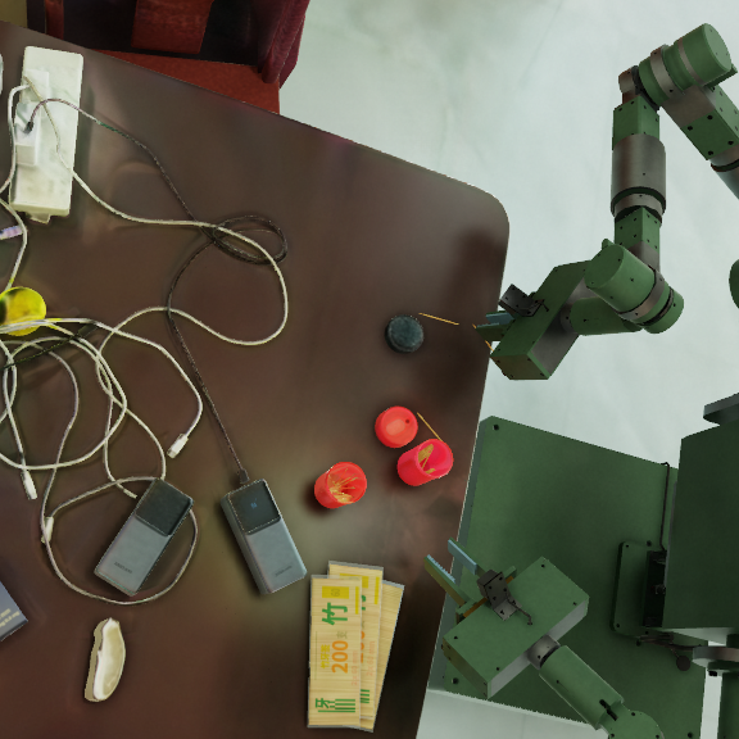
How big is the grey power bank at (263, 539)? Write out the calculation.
Physical size ≈ 12.6 cm
Edges: (240, 487), (285, 586)
Apparent size = √((285 − 240)² + (586 − 487)²) = 109 px
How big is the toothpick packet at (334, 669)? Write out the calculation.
Physical size ≈ 17.6 cm
Edges: (333, 727), (336, 574)
Apparent size = √((336 − 333)² + (727 − 574)²) = 153 px
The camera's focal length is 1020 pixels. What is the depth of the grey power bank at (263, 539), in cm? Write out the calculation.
Distance from the camera = focal length × physical size ÷ apparent size = 1020 × 12.6 ÷ 109 = 117.9 cm
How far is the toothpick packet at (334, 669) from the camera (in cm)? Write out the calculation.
Distance from the camera = focal length × physical size ÷ apparent size = 1020 × 17.6 ÷ 153 = 117.3 cm
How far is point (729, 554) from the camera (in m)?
1.271
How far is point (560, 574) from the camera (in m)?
1.147
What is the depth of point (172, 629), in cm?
120.0
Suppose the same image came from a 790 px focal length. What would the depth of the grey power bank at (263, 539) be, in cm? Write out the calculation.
Distance from the camera = focal length × physical size ÷ apparent size = 790 × 12.6 ÷ 109 = 91.3 cm
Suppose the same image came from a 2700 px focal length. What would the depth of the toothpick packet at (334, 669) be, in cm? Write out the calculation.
Distance from the camera = focal length × physical size ÷ apparent size = 2700 × 17.6 ÷ 153 = 310.6 cm
